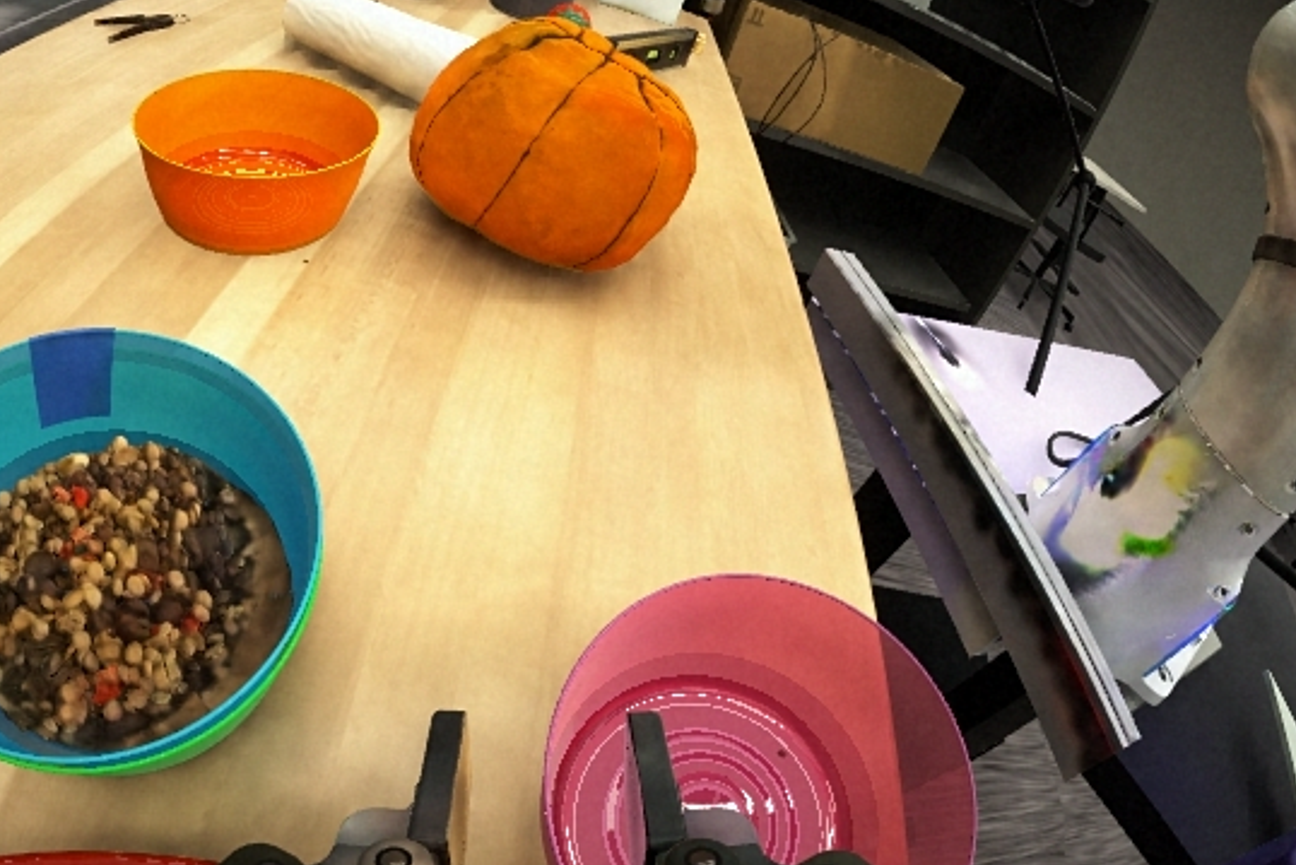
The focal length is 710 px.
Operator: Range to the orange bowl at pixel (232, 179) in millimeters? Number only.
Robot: 260
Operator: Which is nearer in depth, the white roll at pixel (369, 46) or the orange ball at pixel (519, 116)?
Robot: orange ball
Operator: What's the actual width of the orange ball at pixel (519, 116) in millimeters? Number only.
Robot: 132
